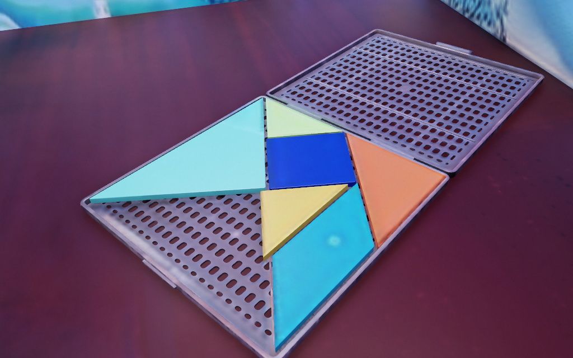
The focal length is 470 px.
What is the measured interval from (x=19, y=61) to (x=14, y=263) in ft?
0.817

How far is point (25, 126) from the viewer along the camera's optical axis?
1.080 feet

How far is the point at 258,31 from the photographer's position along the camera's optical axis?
441 millimetres

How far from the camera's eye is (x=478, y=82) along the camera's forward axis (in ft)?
1.147

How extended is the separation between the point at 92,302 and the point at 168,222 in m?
0.055

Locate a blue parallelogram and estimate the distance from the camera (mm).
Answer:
[324, 243], 229 mm

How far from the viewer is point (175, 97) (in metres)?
0.352

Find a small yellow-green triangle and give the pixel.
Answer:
[299, 125]

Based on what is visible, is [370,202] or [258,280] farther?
[370,202]

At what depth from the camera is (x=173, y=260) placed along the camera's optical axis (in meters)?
0.229

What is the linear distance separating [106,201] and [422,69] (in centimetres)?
25.1

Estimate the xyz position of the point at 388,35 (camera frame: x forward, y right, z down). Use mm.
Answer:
(418, 90, -127)

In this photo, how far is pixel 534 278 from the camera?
0.215 meters

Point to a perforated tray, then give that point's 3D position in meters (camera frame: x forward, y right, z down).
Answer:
[527, 78], at (0.351, 0.179, -0.075)

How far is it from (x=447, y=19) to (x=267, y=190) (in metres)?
0.295

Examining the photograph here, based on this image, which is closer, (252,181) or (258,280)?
(258,280)

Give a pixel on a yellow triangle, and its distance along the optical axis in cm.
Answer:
(283,209), 24.8 cm

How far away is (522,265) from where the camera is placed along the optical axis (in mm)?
221

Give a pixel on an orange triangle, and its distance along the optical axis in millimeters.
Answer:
(380, 184), 260 millimeters

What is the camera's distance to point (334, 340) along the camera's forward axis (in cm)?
19.5

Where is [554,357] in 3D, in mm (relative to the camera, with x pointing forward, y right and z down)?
(186, 105, 70)

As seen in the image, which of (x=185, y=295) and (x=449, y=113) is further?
(x=449, y=113)

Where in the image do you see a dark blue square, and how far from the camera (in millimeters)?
(299, 170), 272 millimeters
